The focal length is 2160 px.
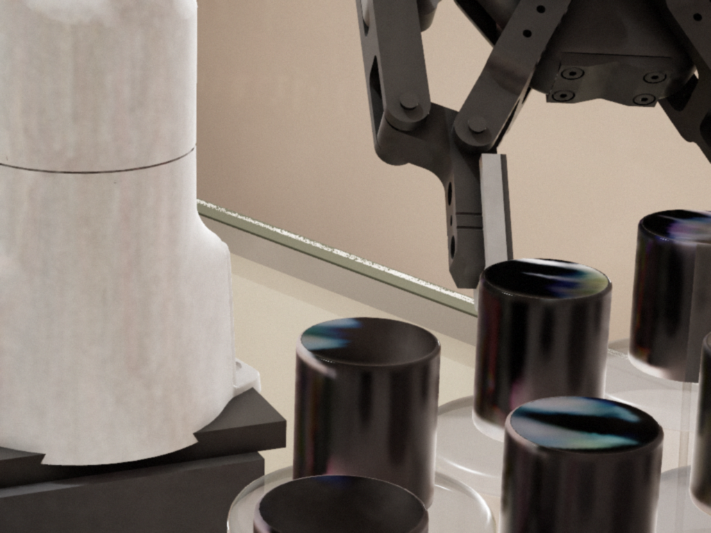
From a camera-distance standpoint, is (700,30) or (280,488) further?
(700,30)

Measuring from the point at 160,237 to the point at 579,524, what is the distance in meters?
0.66

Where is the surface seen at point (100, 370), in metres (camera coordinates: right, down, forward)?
(-0.120, 0.049, 1.019)

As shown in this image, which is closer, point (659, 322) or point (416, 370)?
point (416, 370)

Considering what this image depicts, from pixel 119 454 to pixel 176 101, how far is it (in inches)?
6.67

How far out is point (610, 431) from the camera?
38.1 cm

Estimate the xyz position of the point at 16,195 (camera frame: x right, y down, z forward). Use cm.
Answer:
(-15.7, -3.3, 100.2)

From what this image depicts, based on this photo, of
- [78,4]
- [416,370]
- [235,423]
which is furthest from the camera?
[235,423]

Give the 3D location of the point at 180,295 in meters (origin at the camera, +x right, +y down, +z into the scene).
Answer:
(-0.084, 0.014, 1.040)

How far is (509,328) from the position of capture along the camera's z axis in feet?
1.48

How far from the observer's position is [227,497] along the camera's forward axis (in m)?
1.06

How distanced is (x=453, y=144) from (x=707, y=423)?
16.8cm

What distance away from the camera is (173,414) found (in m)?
1.04

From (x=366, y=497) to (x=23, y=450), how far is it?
0.69 metres

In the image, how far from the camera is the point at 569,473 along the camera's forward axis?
37.2 cm

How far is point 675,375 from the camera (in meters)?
0.49

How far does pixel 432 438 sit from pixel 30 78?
59.5 cm

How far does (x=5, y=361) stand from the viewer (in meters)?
1.02

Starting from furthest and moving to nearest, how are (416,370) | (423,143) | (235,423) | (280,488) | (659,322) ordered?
(235,423) → (423,143) → (659,322) → (416,370) → (280,488)

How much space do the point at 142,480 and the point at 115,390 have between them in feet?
0.16

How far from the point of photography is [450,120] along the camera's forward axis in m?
0.58

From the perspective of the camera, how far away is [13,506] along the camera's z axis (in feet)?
3.32
